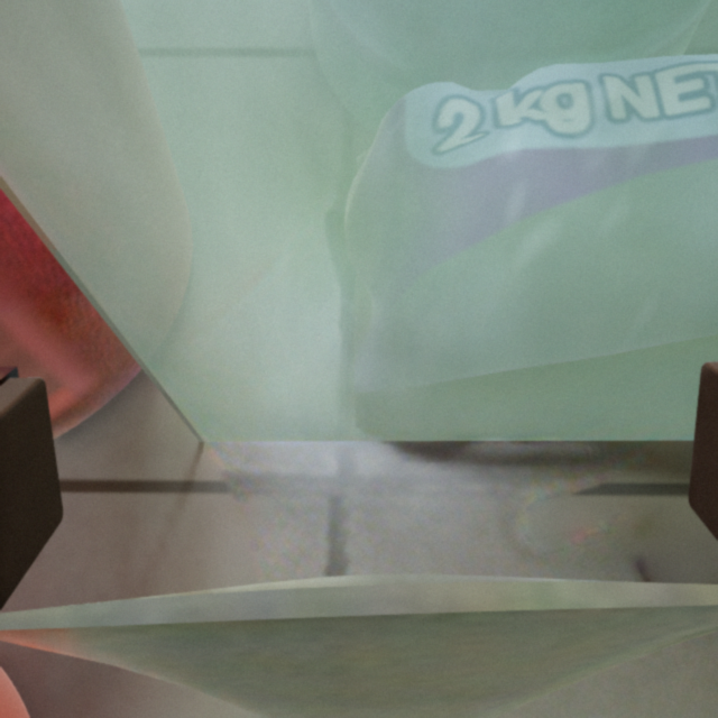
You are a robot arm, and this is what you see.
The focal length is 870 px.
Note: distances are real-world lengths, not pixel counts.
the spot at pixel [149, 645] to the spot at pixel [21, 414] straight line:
1.0 inches
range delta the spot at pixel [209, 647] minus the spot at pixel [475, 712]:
-1.4 inches
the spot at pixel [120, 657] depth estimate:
2.8 inches
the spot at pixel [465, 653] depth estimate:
2.8 inches
